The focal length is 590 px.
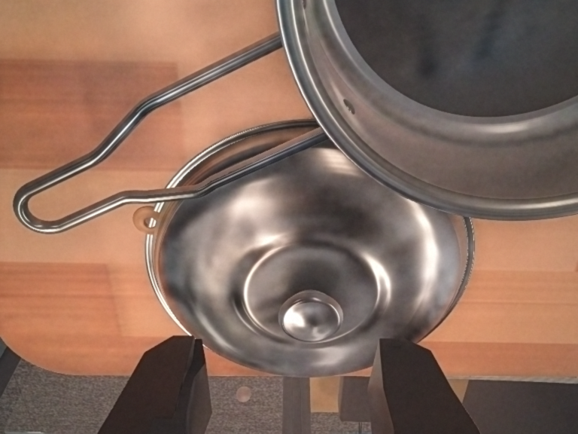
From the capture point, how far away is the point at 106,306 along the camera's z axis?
0.578 feet

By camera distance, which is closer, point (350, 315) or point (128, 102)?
point (128, 102)

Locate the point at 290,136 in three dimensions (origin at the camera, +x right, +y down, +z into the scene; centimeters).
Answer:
(0.0, -1.9, 14.0)

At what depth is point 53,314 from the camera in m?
0.18

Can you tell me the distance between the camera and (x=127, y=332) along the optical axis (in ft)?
0.60

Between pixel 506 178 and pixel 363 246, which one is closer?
pixel 506 178

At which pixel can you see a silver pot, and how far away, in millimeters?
[369,74], 133 millimeters

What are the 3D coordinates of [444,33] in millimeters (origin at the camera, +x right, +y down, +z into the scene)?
(33, -40, 127)

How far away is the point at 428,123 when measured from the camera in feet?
0.45

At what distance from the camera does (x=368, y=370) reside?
192mm

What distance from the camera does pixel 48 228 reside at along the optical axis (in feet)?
0.41

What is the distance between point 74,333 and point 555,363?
0.500 ft

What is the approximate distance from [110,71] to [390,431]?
97 millimetres

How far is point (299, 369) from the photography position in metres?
0.18

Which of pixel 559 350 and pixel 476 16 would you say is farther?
pixel 559 350

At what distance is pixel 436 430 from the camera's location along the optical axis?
4.25 inches

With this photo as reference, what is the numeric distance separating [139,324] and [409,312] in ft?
0.27

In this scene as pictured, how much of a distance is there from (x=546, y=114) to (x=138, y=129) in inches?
3.79
